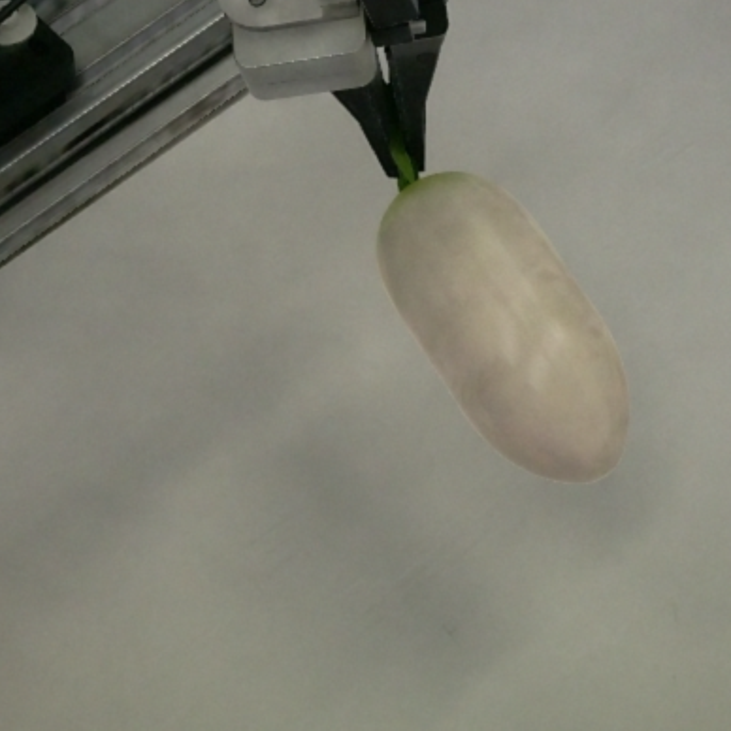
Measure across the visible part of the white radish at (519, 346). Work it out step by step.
Real size ≈ 14.3 cm
Endpoints: (390, 152), (606, 476)
Apparent size = √((606 - 390)² + (476 - 152)²) = 389 px
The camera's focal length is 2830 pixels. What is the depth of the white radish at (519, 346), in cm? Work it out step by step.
Distance from the camera = focal length · real size / apparent size = 2830 · 14.3 / 389 = 104.0 cm
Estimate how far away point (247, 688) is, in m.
1.042
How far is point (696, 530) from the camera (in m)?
1.074
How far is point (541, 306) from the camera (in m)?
0.965
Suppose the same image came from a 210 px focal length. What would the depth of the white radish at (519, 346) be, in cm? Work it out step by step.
Distance from the camera = focal length · real size / apparent size = 210 · 14.3 / 389 = 7.7 cm
